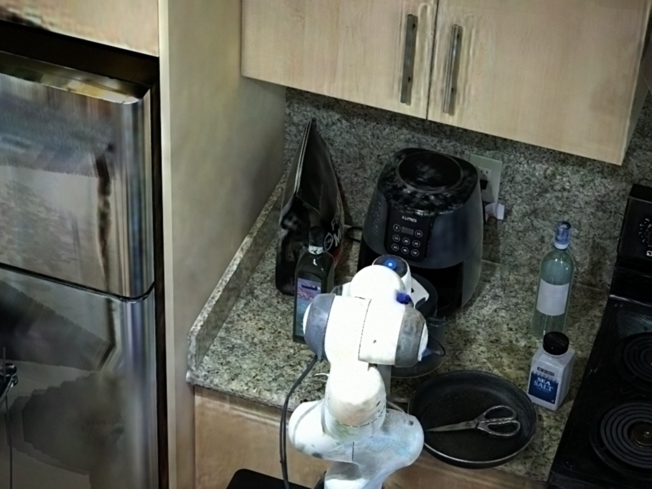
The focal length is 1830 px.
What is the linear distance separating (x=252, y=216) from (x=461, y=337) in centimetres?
55.0

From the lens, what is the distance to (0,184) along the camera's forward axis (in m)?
3.592

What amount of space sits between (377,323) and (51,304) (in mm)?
874

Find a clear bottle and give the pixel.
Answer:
(552, 284)

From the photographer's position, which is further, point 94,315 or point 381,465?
point 94,315

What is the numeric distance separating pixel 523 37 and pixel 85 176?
884mm

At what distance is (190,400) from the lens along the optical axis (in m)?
4.071

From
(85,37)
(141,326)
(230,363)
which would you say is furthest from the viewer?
(230,363)

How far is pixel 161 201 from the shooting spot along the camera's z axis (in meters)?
3.634

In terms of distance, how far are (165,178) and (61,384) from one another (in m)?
0.597

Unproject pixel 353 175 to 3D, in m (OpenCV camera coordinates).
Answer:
(0.063, -0.162, 4.289)

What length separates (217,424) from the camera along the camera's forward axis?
410.8 centimetres

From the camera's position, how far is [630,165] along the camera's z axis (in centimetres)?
400.8

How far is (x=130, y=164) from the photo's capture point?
3.452 m

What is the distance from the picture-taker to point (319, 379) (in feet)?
12.708

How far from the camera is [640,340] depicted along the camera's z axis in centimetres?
405.7

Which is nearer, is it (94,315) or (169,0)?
(169,0)

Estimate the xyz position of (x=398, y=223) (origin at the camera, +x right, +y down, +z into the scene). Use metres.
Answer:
(0.157, -0.046, 3.978)
